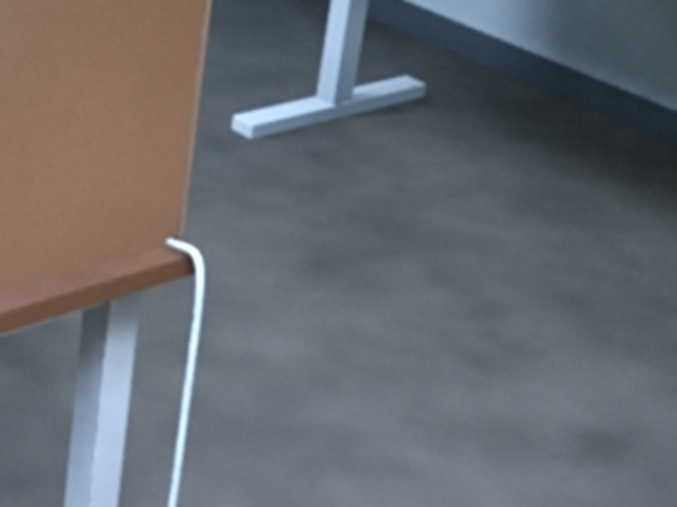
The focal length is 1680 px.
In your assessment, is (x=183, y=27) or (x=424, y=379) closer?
(x=183, y=27)

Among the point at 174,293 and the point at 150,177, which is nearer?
the point at 150,177

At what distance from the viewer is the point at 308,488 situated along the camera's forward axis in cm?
274.7

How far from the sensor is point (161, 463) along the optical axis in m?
2.746

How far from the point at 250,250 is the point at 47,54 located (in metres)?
1.969

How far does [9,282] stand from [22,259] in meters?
0.026

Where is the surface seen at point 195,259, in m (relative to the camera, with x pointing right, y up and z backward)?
(-0.150, -0.007, -1.758)

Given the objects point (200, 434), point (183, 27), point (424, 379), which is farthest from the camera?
point (424, 379)

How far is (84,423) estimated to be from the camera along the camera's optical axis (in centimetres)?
186.7

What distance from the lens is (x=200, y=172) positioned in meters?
3.846

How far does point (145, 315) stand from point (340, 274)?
0.475 m

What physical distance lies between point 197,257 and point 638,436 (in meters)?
1.515

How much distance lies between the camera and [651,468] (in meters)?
2.971

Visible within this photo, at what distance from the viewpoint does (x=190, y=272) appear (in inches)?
70.28

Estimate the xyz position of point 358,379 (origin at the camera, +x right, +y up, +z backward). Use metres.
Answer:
(0.036, -0.232, -3.096)

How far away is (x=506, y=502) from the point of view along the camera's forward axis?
2801 mm

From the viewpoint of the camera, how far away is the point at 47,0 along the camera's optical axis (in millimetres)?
1531

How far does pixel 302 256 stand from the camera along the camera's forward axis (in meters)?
3.530

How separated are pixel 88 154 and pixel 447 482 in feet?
4.414

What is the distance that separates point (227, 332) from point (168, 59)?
1.544 metres

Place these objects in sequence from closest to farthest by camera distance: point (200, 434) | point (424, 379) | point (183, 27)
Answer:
point (183, 27) → point (200, 434) → point (424, 379)

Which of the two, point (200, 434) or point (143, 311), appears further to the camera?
point (143, 311)

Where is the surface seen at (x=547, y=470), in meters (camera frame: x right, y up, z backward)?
(0.360, -0.374, -2.913)
